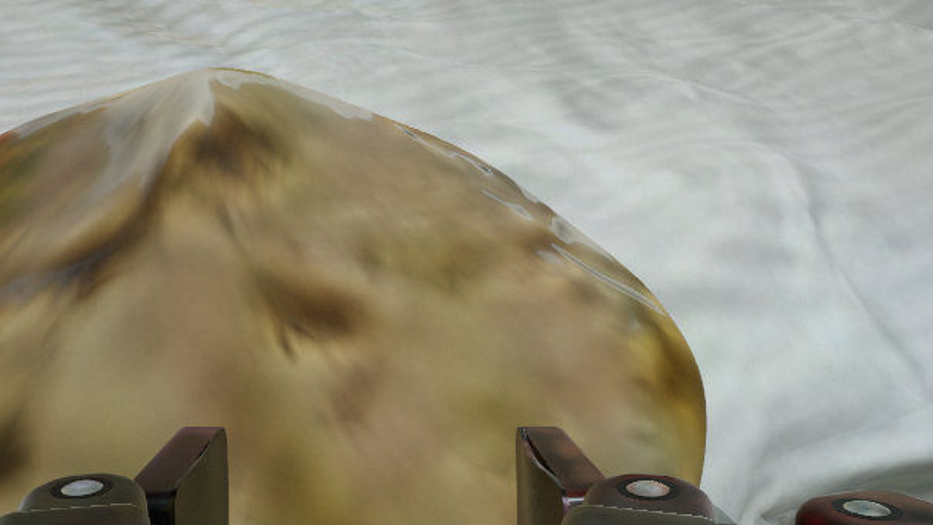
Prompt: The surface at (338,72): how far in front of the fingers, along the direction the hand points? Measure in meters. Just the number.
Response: 0.393

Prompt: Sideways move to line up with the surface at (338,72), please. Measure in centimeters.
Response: 2.3 to the left

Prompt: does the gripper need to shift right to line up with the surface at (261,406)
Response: No

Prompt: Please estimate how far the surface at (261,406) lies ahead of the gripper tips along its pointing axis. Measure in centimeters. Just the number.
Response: 2.0

